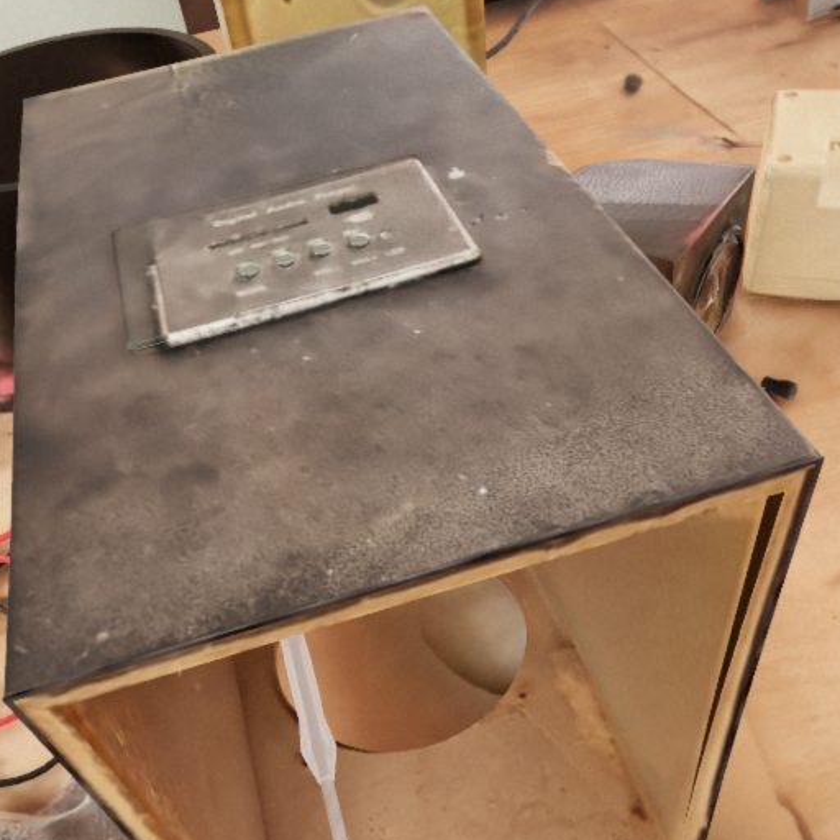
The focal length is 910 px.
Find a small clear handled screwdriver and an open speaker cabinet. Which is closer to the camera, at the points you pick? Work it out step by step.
Small clear handled screwdriver: pixel (317, 740), depth ≈ 34.2 cm
Open speaker cabinet: pixel (317, 294), depth ≈ 21.4 cm
Compare the depths: 21.4 < 34.2
Closer: open speaker cabinet
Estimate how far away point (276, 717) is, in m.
0.365
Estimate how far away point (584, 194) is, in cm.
23.4
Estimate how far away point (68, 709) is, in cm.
18.1
